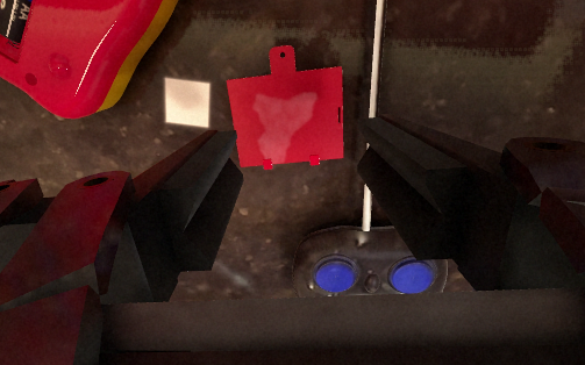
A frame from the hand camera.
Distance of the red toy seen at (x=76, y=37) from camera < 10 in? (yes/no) Yes.
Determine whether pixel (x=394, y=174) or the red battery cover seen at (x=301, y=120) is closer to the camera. Pixel (x=394, y=174).
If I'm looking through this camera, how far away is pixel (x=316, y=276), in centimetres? 15.6 cm.
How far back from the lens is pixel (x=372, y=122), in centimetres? 9.6 cm.
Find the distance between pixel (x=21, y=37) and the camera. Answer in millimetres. 100 mm.
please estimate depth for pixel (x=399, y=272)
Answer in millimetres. 156 mm.
